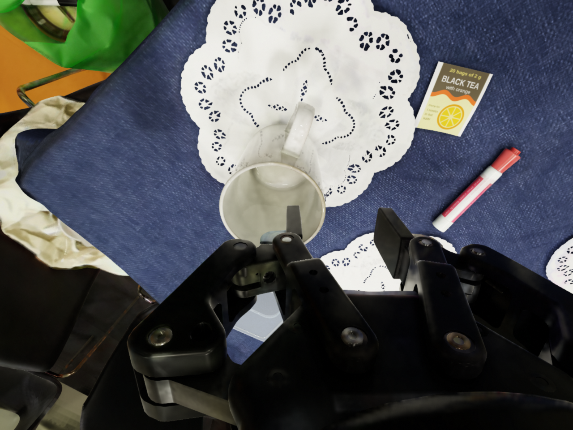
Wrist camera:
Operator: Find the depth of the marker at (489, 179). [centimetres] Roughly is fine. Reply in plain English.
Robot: The marker at (489, 179) has a depth from the camera of 34 centimetres.
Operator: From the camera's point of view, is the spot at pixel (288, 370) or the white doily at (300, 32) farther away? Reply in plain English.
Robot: Looking at the white doily at (300, 32) and the spot at pixel (288, 370), the one further back is the white doily at (300, 32).
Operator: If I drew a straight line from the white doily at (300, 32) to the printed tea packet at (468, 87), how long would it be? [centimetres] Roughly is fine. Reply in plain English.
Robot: The distance from the white doily at (300, 32) to the printed tea packet at (468, 87) is 18 centimetres.
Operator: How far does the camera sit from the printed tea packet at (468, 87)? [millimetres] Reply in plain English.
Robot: The printed tea packet at (468, 87) sits 303 millimetres from the camera.
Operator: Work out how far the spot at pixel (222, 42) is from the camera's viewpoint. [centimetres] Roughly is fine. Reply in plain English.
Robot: Looking through the camera, the spot at pixel (222, 42) is about 30 centimetres away.
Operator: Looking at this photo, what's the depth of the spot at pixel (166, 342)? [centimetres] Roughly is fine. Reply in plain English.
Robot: From where the picture was taken, the spot at pixel (166, 342) is about 7 centimetres away.
